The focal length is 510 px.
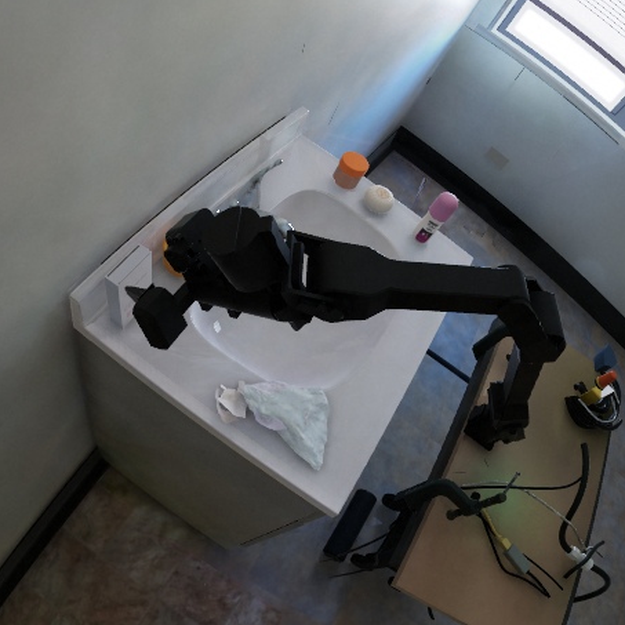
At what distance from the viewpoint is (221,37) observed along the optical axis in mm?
551

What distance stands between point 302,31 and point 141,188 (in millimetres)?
365

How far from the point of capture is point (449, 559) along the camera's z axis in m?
0.719

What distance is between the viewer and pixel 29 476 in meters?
0.894

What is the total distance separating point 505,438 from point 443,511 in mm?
158

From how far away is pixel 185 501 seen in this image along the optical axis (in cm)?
114.8

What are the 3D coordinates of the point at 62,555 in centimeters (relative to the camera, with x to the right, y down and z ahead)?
(-69.9, 65.4, 118.0)

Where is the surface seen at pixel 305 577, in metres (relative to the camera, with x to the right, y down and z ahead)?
(-0.024, 0.785, 1.375)

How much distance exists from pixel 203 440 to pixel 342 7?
0.768 m

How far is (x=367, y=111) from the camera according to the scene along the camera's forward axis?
62.08 inches

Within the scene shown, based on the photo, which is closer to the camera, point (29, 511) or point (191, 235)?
point (191, 235)

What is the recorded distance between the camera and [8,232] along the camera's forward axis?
0.434 metres

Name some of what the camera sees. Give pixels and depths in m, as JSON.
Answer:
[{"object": "crumpled tissue", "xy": [311, 414], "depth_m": 0.702}]

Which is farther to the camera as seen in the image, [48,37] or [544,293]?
[544,293]

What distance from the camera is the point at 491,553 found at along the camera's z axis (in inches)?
29.40

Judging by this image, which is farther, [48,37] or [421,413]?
[421,413]

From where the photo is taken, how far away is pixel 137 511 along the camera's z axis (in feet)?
4.325

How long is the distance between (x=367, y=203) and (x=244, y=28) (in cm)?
45.9
